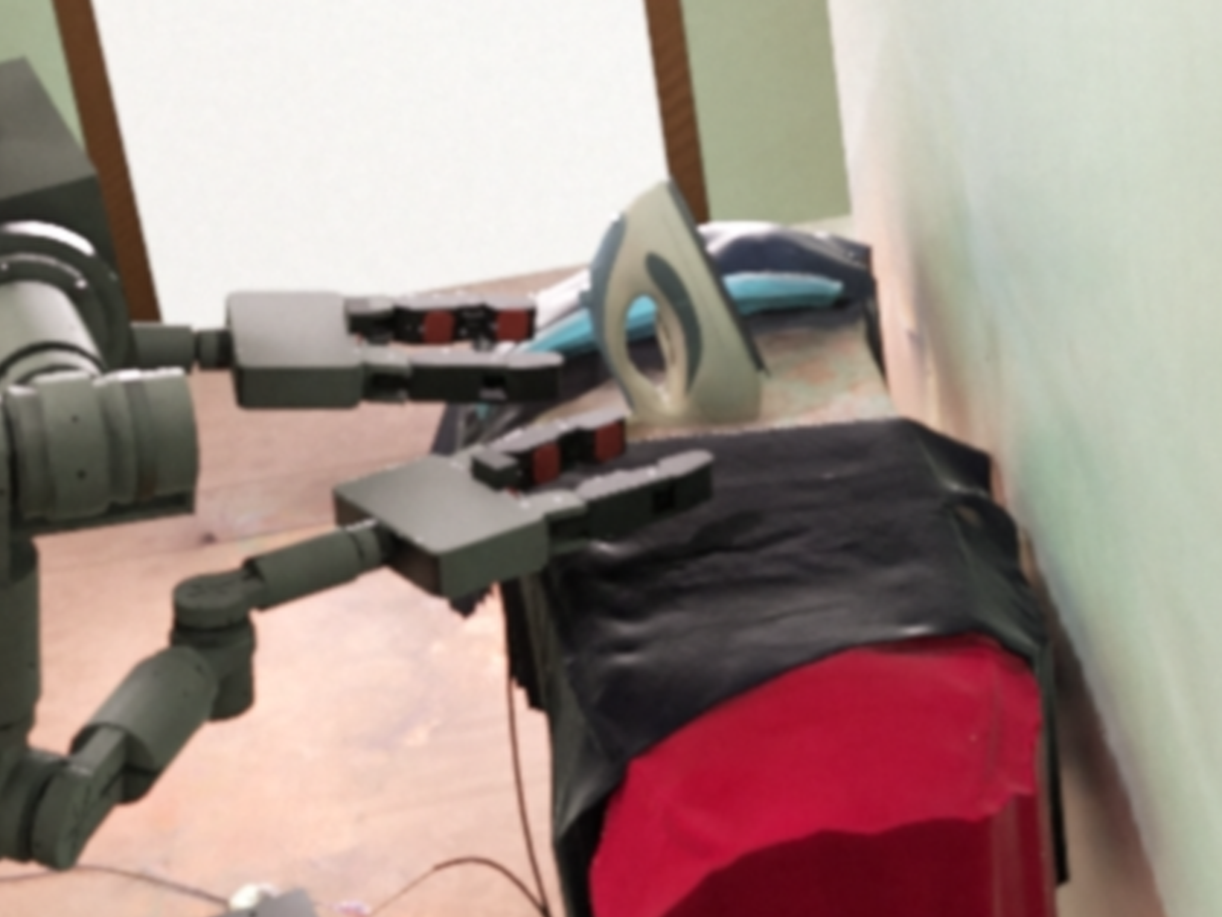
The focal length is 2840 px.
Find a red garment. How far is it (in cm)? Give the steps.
Location: (952, 825)
Endpoints: (596, 914), (1052, 847)
Apparent size = √((1052 − 596)² + (914 − 847)²) = 461 px
True size ≈ 35.6 cm
Distance = focal length × true size ÷ apparent size = 2840 × 35.6 ÷ 461 = 219.3 cm
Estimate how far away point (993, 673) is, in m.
2.278
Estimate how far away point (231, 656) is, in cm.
228.0
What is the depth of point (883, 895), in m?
2.120
